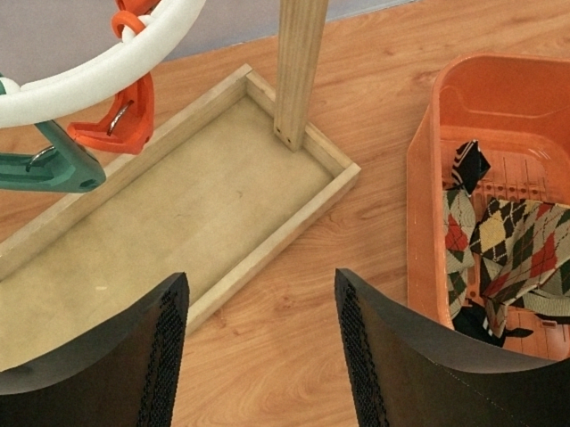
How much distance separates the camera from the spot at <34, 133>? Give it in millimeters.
Roughly 657 mm from the viewpoint.
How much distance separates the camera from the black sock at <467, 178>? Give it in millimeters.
Roughly 583 mm from the viewpoint.
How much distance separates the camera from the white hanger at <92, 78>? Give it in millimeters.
Roughly 119 mm from the viewpoint.
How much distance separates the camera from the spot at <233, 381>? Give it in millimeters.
Roughly 542 mm from the viewpoint.
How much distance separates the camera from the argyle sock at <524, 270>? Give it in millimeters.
Roughly 535 mm from the viewpoint.
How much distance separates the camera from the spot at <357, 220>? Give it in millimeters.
Roughly 622 mm from the viewpoint.
